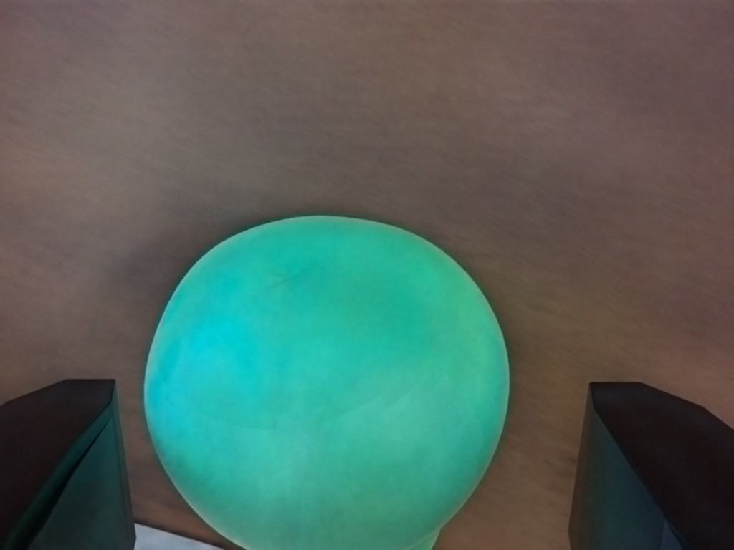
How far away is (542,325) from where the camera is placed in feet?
0.365

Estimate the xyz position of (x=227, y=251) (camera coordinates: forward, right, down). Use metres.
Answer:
(0.085, -0.015, -0.003)

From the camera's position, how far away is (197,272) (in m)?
0.085

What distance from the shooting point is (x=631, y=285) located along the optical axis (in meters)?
0.109

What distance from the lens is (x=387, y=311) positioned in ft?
0.245

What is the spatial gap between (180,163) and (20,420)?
4.1 cm

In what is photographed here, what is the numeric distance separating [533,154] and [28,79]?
67 millimetres

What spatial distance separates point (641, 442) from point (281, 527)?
36 mm

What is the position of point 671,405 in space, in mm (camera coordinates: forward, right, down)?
(83, 33, 14)

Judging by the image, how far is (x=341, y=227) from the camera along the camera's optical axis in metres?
0.084

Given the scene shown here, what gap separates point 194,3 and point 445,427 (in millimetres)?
62

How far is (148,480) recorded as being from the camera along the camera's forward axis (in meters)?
0.120

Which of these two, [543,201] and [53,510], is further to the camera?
[543,201]

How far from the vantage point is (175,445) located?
3.06 inches

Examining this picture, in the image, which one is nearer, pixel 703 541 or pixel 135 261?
pixel 703 541

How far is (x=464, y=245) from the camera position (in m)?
0.107

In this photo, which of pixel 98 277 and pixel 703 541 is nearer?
pixel 703 541
